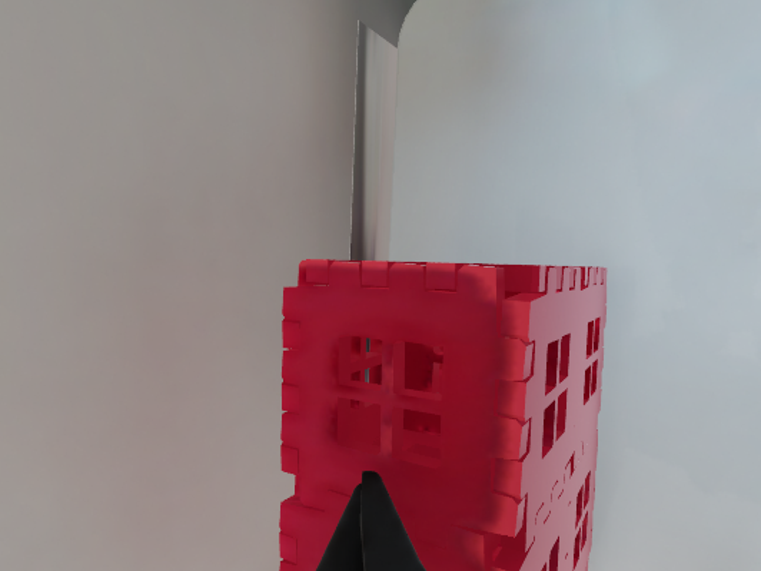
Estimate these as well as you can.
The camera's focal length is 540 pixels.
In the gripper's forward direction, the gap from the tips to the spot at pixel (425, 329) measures 0.7 centimetres.
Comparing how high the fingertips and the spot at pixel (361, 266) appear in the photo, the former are lower.
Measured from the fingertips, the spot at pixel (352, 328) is 3.5 centimetres away.
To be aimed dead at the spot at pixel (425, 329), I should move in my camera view up.
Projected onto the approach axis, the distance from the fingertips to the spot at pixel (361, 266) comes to 1.9 centimetres.
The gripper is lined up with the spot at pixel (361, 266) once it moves 0.1 centimetres to the left and 4.3 centimetres up.
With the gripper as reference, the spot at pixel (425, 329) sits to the right.
